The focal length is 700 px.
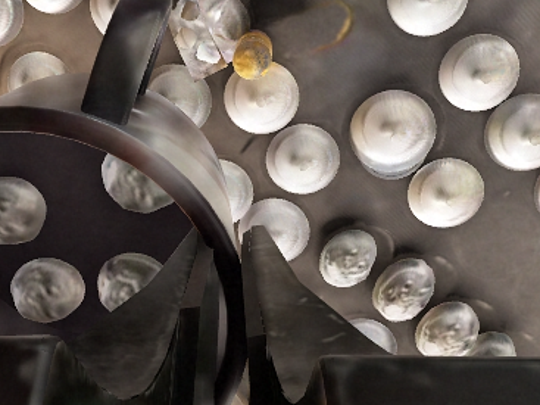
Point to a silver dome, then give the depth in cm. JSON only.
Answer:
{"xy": [445, 326], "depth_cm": 29.4}

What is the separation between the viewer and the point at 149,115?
14.7 cm

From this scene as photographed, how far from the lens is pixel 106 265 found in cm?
18.4

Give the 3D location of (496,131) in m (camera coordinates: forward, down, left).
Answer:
(0.273, -0.027, -0.084)

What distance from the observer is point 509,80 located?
0.266 meters

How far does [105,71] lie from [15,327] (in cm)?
9.2

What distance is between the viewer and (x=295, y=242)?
0.945 ft

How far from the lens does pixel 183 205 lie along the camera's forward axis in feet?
0.396

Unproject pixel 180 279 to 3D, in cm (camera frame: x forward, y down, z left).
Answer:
(11.0, 1.2, 1.4)

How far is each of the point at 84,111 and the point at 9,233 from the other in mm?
63

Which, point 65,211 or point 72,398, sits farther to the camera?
point 65,211

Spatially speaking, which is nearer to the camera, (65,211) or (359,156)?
(65,211)

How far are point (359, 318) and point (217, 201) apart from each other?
0.587 feet

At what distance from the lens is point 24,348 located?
0.033 meters

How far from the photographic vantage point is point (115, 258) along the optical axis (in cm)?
18.5

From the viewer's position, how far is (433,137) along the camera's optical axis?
0.895 feet

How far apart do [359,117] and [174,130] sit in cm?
13.2
